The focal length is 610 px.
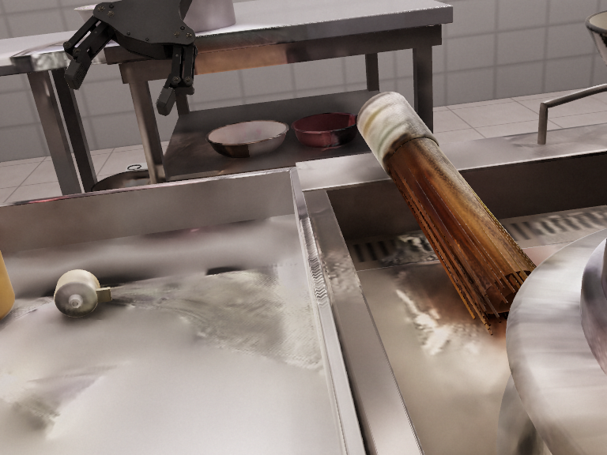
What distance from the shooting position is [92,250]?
667 mm

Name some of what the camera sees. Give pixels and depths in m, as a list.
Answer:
- bamboo wok brush [474,236]: 0.481 m
- shallow round bowl [268,141]: 1.639 m
- dark red basin [311,128]: 1.799 m

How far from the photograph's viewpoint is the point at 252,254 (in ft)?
2.030

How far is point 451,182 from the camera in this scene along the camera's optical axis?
52.6 cm

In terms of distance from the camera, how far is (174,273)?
0.600 m

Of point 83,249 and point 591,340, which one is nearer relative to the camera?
point 591,340

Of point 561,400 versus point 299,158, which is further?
point 299,158

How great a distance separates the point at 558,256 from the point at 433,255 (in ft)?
0.553

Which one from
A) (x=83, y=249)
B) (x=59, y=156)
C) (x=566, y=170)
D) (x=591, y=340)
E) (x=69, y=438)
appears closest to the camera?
(x=591, y=340)

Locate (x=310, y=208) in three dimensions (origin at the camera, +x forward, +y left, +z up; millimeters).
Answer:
(574, -6, 18)

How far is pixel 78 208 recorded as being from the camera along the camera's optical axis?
2.206 ft

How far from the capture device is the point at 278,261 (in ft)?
1.970

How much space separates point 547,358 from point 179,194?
46.5cm

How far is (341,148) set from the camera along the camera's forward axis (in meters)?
1.654

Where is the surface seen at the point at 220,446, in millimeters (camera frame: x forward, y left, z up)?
(385, 52, -137)

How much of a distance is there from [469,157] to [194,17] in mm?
984

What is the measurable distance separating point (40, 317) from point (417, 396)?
343 mm

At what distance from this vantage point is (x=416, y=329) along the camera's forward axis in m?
0.481
